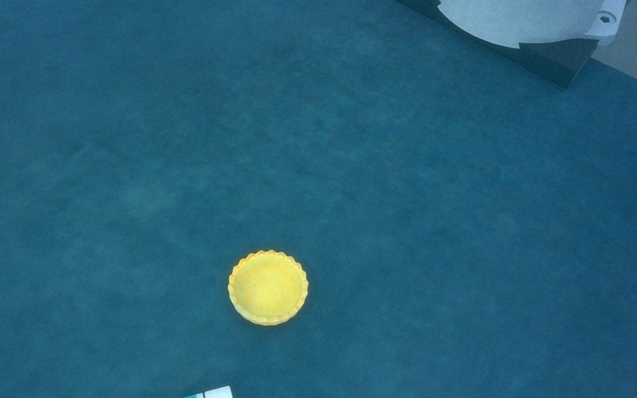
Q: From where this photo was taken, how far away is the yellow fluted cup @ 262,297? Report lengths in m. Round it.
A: 0.39 m
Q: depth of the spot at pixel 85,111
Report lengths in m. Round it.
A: 0.48 m
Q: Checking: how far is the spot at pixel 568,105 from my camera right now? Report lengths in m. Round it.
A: 0.52 m
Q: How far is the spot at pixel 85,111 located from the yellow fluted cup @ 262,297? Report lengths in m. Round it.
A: 0.20 m
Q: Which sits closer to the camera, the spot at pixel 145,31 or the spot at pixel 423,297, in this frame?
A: the spot at pixel 423,297
